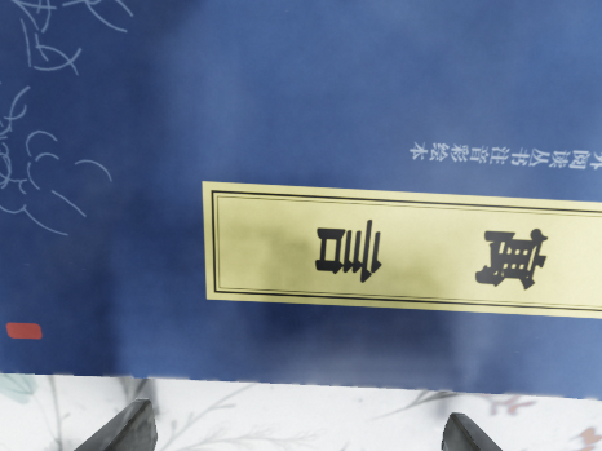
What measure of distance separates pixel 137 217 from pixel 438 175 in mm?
59

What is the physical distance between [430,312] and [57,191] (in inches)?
3.13

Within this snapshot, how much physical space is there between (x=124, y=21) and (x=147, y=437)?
0.095 m

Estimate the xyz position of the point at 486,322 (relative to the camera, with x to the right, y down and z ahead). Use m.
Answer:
(0.041, 0.021, 0.074)

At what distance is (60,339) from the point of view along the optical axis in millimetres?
76

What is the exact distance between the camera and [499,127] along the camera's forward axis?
62 mm

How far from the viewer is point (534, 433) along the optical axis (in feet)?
0.327

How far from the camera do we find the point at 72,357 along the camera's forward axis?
0.077m

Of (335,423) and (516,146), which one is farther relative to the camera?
(335,423)

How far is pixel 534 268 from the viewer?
2.77 inches

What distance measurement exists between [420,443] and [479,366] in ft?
0.134

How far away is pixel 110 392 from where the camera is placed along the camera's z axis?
96 millimetres

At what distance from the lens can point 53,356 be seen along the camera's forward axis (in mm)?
77

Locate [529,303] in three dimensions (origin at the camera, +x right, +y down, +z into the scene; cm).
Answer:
(4.9, 1.7, 7.3)

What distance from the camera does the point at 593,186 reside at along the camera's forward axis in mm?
65

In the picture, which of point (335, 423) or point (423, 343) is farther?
point (335, 423)

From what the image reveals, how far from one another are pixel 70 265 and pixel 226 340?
3.6cm

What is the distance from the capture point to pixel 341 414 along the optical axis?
98 mm

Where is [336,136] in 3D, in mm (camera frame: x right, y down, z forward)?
(7, -16, 63)

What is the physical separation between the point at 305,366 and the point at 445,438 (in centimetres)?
4.7

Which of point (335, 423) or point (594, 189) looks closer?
point (594, 189)
